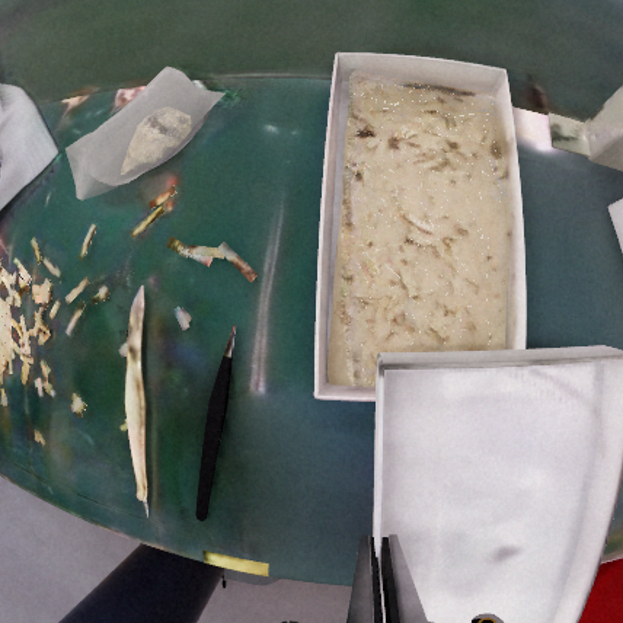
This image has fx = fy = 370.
In the image seen by the wrist camera, must the arm shift upward or downward to aim at the white tray sheet at (16,118)?
1) up 2) down
1) up
What forward advance puts the fingertips level with the white tray sheet at (16,118)?
1) 75 mm 2) 45 mm
2) 45 mm
In which direction and by how much should the end effector translate sideways to align with the white tray sheet at (16,118)?
1) 332 mm to the left 2) 332 mm to the right
1) 332 mm to the left
